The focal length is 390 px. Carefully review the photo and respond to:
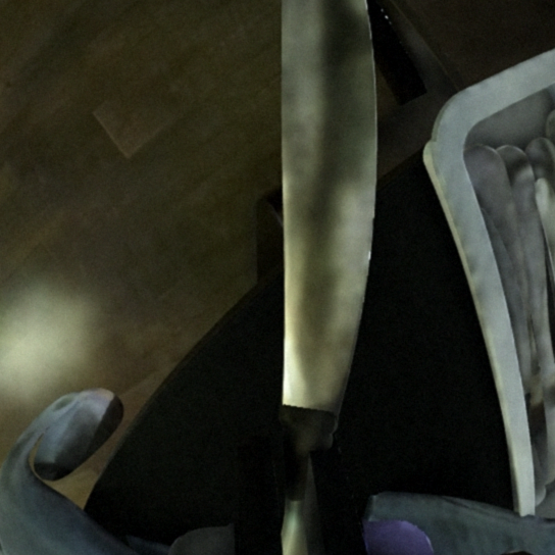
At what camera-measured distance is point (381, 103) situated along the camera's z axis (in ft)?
2.654

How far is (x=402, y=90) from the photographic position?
784 millimetres

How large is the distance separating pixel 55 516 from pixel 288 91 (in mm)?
232

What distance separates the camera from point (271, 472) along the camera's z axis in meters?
0.070

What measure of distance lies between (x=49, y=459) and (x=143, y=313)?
2.325 ft

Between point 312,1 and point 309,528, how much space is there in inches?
4.08

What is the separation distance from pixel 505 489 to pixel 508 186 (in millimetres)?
194

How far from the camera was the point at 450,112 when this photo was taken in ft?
0.295

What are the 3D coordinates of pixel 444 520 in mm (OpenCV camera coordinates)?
(88, 128, 163)

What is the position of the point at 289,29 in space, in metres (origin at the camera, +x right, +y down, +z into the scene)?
(0.003, -0.044, 0.059)

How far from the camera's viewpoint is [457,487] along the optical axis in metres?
0.191

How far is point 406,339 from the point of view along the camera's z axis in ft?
0.521

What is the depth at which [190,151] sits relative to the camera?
2.680ft

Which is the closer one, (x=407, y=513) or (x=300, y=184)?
(x=300, y=184)

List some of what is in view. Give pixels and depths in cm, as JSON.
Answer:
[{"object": "light blue towel", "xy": [29, 526], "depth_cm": 16.9}]

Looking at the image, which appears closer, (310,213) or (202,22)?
(310,213)

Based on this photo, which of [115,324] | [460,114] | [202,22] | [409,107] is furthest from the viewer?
[115,324]

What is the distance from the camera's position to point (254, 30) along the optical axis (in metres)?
0.746
